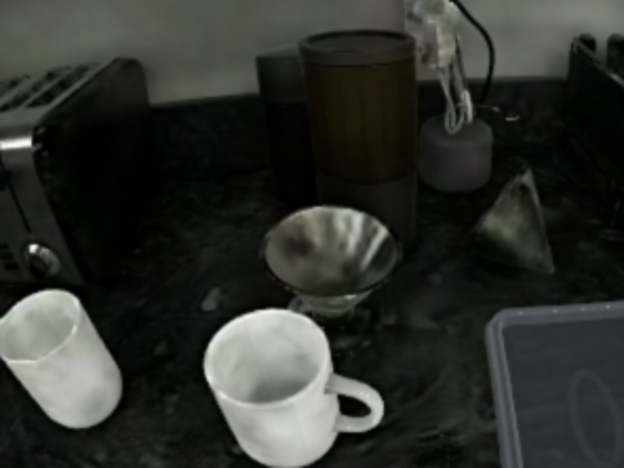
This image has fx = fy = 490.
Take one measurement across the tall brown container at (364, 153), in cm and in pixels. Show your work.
Real span ≈ 9.6 cm
Opposite edges: (312, 156), (417, 152)
Span in pixels = √((417 − 312)² + (156 − 152)²) = 105 px
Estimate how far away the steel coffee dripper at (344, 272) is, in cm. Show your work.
Real span ≈ 11.9 cm
Opposite edges: (291, 214), (383, 316)
Span in pixels = √((383 − 291)² + (316 − 214)²) = 137 px
Depth = focal length × real span / span in pixels = 490 × 11.9 / 137 = 42.6 cm
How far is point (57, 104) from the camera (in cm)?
41.3
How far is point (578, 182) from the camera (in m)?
0.559
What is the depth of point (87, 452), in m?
0.296
